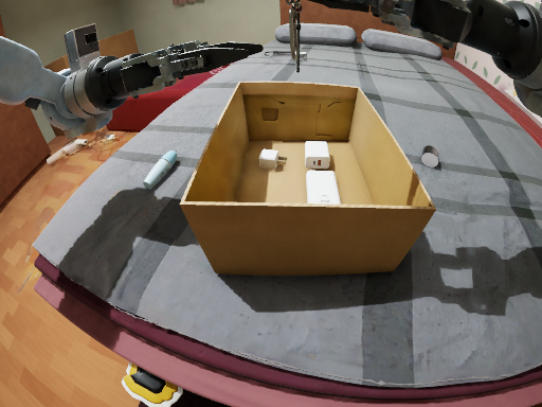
How far does the camera sit from the point at x=237, y=184?
Answer:
38.5 cm
Which would the camera see as farther away: the brown cardboard box at x=385, y=193 or the dark glossy rounded cap at x=427, y=157?
Answer:
the dark glossy rounded cap
How far off is the small white charger plug at x=267, y=160 from whoever took this picture?
Answer:
40.0 cm
From this vantage point, how far off is the cosmetic tube at x=162, y=164?
Answer:
41.4 cm
So how far away from us is the large white charger plug at x=314, y=151 in this picture?
Answer:
40.1 cm
At what distance from the camera does the point at x=456, y=297 appear?
Answer:
23.1 cm
Guess how far the point at x=244, y=192 is from the lens.
Answer:
37.6 cm
